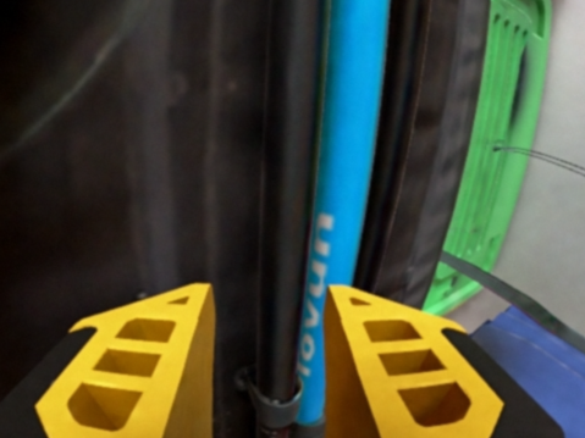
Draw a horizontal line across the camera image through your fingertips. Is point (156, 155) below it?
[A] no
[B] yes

A

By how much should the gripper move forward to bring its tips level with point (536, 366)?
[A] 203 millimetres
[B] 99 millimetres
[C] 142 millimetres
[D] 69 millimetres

B

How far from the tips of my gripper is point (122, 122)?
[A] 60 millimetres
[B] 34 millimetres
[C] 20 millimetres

A

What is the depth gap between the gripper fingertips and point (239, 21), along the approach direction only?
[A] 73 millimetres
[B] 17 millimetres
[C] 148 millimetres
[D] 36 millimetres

D

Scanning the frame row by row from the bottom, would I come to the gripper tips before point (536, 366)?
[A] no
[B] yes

A

